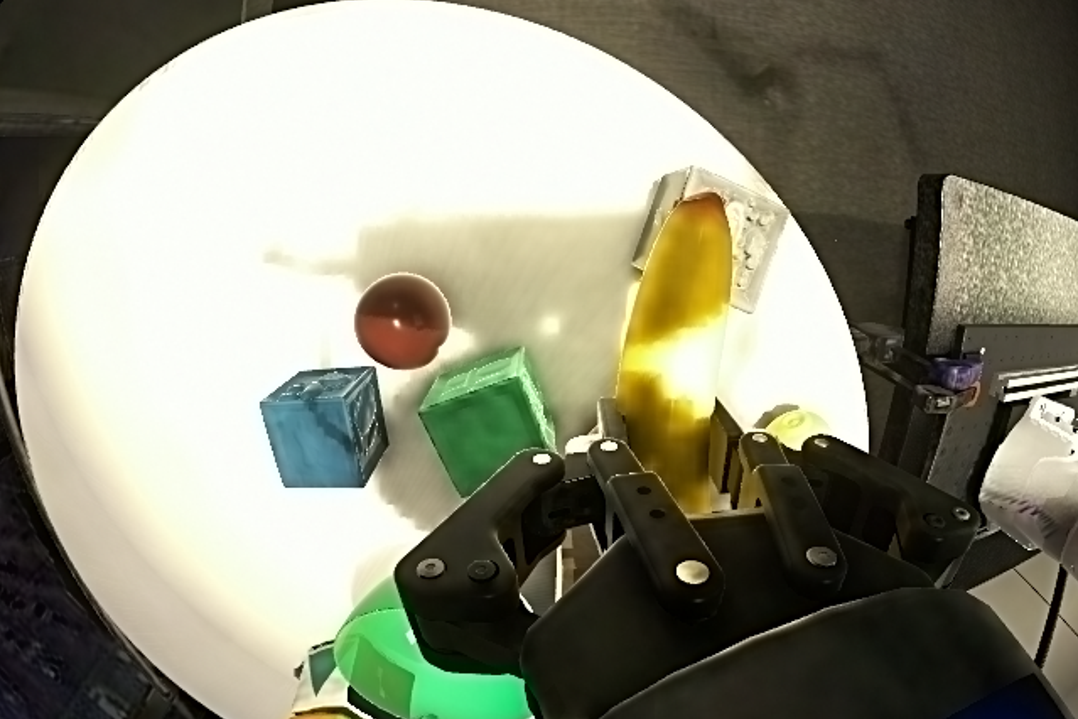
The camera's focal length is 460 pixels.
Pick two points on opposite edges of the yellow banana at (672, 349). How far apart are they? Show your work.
Physical size ≈ 3.3 cm
Opposite edges: (622, 345), (721, 354)
Size in the image = √((721 - 622)² + (354 - 345)²) = 99 px
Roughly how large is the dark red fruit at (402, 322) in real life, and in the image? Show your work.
Physical size ≈ 4.9 cm
Opposite edges: (402, 273), (402, 371)
Size in the image = 371 - 273 = 98 px
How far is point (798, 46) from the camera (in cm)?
105.7
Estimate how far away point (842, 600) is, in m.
0.066
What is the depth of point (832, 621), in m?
0.036
